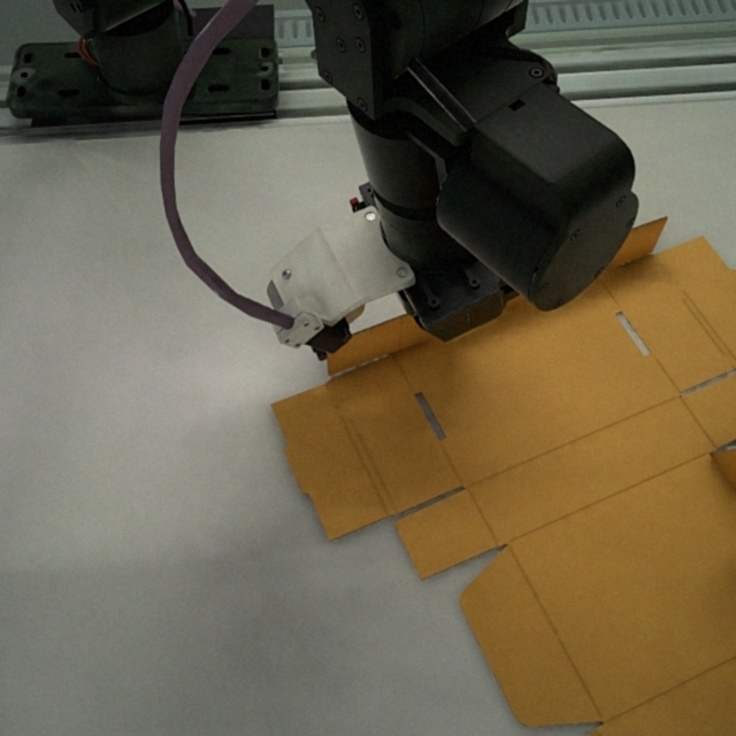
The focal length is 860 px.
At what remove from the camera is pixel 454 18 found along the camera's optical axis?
301 millimetres

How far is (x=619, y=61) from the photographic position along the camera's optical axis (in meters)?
0.678

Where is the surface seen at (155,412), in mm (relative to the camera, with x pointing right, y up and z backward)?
(-130, -27, -528)

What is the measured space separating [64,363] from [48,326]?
0.107 feet

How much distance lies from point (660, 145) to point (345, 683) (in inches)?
17.24

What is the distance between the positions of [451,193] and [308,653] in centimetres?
25.7

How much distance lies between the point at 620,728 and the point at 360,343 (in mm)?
250

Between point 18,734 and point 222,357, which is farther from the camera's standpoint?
point 222,357

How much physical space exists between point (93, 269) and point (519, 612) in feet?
1.161

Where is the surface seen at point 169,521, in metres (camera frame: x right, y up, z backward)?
(-0.114, -0.088, -0.493)

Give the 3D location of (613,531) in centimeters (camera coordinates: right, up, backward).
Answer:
(13.8, -9.2, -48.2)

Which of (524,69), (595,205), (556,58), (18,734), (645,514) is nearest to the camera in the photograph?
(595,205)

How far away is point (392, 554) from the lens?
1.577 feet

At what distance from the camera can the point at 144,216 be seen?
23.82 inches

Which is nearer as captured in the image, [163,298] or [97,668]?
[97,668]

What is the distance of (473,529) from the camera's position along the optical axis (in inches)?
19.06

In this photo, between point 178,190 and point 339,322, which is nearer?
point 339,322

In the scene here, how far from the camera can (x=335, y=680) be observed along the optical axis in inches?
17.64

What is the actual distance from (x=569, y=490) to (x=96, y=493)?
10.83 inches

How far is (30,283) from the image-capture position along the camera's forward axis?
0.578 metres

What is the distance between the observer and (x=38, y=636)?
0.462 meters

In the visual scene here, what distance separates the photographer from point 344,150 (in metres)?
0.633

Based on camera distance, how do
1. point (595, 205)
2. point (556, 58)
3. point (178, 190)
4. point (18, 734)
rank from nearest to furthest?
point (595, 205) → point (18, 734) → point (178, 190) → point (556, 58)
